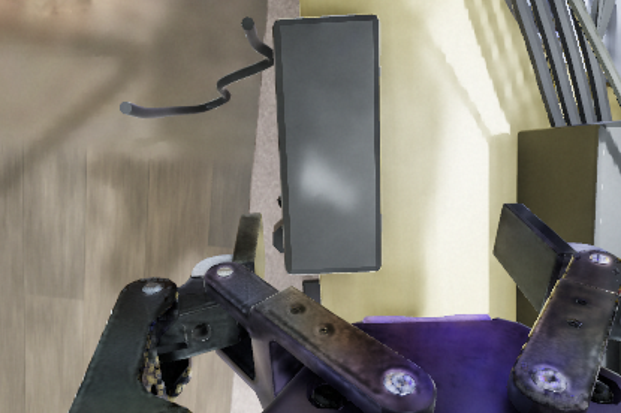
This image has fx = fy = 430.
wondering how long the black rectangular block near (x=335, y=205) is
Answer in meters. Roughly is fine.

0.16 m

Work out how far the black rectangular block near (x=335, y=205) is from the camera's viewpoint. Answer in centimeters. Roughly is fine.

27 cm

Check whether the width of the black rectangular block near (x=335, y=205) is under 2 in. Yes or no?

no

